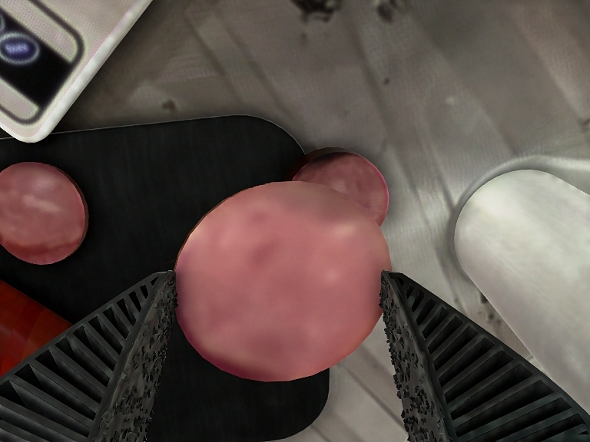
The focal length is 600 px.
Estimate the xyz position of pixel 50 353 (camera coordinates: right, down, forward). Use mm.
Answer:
(-47, 25, 115)

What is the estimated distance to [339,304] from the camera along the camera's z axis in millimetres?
138

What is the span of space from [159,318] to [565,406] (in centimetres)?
8.1

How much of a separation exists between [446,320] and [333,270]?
2.9 centimetres

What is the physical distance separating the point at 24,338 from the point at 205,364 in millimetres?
87

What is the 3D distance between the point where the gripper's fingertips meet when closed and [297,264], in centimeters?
0.9

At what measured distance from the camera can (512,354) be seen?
0.371 ft

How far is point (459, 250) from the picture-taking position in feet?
0.938

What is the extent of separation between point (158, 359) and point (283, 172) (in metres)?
0.151

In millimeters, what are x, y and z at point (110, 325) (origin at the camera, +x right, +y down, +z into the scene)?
(-37, 21, 118)

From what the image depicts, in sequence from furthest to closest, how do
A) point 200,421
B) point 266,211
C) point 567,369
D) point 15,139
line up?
point 200,421, point 15,139, point 567,369, point 266,211

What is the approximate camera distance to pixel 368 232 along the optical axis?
5.31 inches

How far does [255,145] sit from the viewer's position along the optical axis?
0.868 ft

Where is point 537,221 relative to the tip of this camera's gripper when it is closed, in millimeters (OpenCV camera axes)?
(98, -11, 87)

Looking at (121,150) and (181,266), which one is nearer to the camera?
(181,266)

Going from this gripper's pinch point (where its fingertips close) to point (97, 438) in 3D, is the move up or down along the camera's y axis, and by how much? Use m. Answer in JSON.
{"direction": "down", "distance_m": 0.026}

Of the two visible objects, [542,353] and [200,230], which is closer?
[200,230]

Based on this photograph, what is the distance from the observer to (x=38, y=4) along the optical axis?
223 millimetres

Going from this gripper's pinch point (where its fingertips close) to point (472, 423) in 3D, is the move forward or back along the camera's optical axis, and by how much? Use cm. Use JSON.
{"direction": "back", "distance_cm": 3.9}

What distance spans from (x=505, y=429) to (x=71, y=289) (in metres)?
0.227

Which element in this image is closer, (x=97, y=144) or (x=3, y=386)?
(x=3, y=386)

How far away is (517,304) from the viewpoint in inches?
8.71

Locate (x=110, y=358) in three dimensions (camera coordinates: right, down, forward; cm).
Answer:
(-3.5, 2.6, 11.5)

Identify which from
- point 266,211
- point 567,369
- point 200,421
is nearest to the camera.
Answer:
point 266,211

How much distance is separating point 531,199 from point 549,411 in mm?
155

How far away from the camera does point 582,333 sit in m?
0.180

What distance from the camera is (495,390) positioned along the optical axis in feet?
0.371
